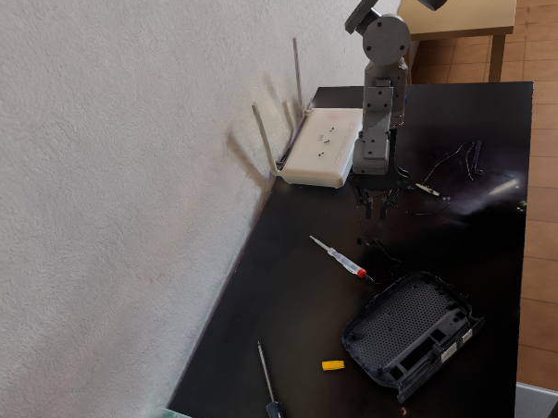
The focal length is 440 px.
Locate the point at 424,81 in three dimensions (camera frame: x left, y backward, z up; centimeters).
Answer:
(-70.1, -218.3, 61.5)

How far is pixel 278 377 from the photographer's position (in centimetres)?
64.6

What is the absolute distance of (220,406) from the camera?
2.098 feet

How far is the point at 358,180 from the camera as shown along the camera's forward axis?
26.54 inches

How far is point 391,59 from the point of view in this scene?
56.9 centimetres

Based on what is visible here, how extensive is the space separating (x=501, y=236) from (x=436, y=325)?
193 mm

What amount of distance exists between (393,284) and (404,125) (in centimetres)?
38.8

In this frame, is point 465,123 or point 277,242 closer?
point 277,242

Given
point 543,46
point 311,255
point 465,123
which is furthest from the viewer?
point 543,46

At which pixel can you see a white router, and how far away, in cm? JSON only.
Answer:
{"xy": [293, 172], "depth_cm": 87.1}

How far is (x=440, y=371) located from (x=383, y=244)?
0.730 ft

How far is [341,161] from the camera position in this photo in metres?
0.85

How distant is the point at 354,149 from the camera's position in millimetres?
545

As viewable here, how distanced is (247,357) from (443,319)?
0.964 ft

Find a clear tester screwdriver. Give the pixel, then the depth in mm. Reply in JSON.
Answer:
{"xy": [352, 265], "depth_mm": 723}

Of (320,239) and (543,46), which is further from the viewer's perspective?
(543,46)

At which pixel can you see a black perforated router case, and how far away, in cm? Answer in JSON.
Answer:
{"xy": [381, 324], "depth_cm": 65.5}

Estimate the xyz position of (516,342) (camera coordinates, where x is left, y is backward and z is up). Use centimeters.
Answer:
(-31.4, -59.7, -17.7)

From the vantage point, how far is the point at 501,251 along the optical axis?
0.69 m

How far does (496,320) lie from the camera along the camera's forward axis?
622mm
